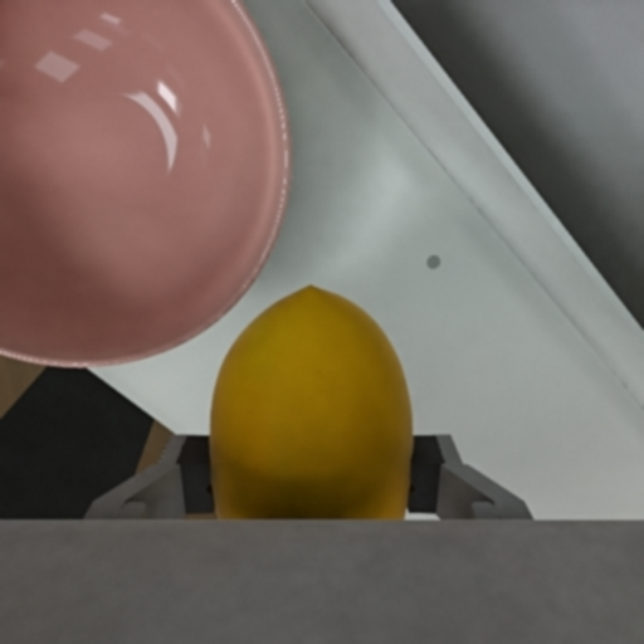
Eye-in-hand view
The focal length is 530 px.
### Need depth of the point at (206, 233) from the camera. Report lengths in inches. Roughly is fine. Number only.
9

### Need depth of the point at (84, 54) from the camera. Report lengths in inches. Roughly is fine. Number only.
8

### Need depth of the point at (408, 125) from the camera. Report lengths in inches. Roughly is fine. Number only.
10

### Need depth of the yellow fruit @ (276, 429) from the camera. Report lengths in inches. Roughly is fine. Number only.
5

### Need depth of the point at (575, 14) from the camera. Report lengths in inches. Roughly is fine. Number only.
8

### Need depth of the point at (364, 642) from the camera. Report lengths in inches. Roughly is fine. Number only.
3

